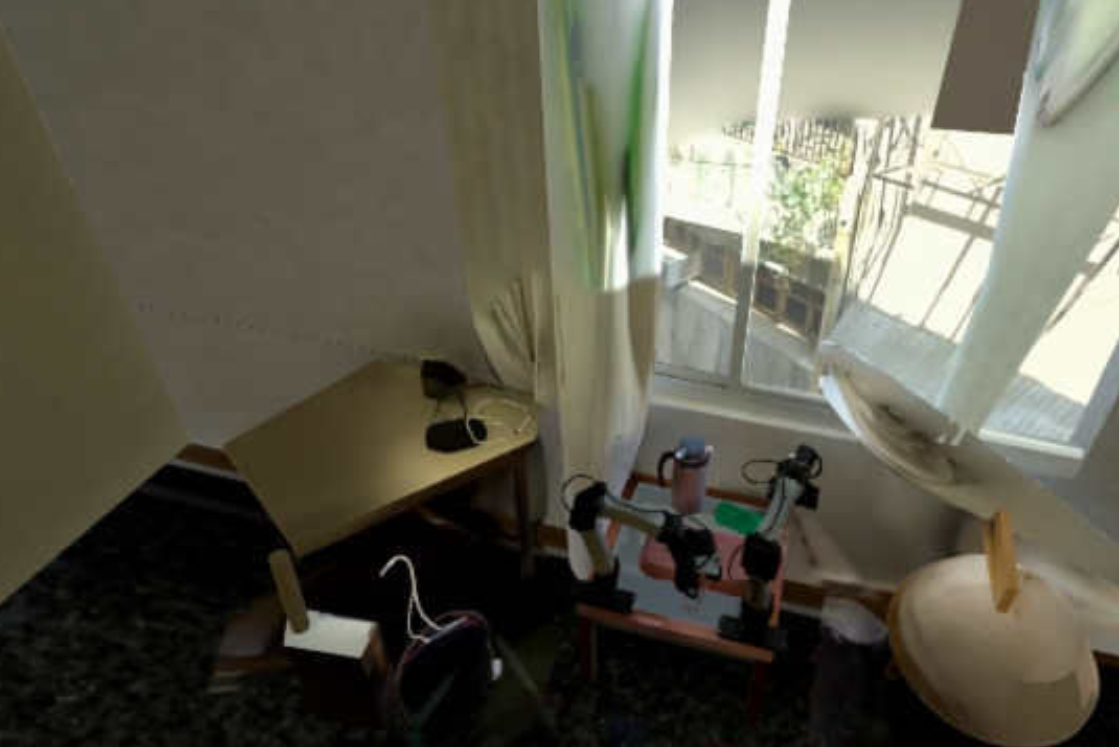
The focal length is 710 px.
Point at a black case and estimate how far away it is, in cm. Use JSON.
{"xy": [452, 438], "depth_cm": 226.5}
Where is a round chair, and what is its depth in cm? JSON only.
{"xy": [961, 630], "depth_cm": 205.0}
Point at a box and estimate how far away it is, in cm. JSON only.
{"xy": [335, 683], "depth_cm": 210.5}
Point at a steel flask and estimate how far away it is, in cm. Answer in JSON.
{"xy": [689, 488], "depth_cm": 239.2}
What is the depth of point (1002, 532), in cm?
201.3
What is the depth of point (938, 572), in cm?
223.7
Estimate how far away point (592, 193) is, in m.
1.786
